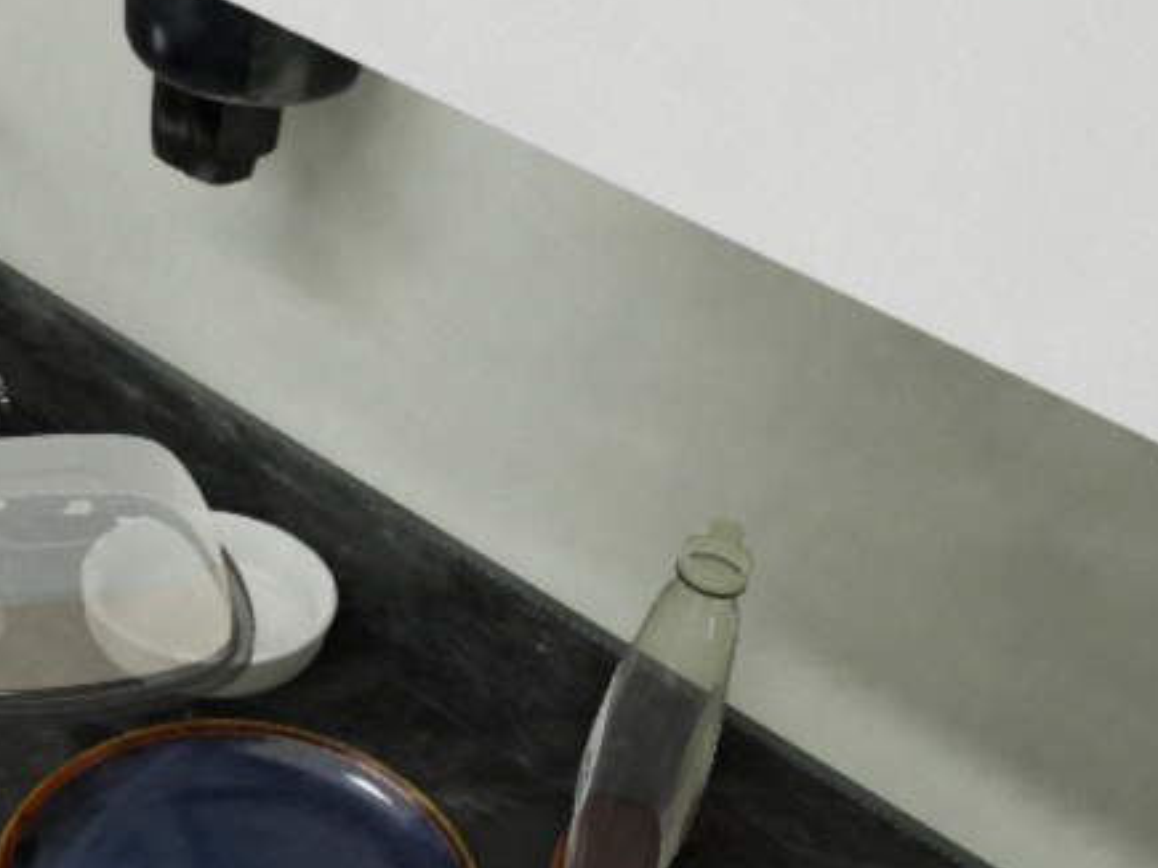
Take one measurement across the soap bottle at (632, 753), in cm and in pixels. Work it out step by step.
Physical size ≈ 5.7 cm
Opposite edges: (588, 739), (705, 778)
Size in the image = sqrt((705 - 588)^2 + (778 - 739)^2) = 123 px
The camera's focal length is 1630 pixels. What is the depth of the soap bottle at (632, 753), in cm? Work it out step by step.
Distance = focal length * physical size / size in the image = 1630 * 5.7 / 123 = 75.5 cm
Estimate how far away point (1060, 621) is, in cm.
68.4
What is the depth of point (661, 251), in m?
0.733
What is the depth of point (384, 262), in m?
0.833
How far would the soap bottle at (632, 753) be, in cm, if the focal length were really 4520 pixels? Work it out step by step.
Distance = focal length * physical size / size in the image = 4520 * 5.7 / 123 = 209.5 cm
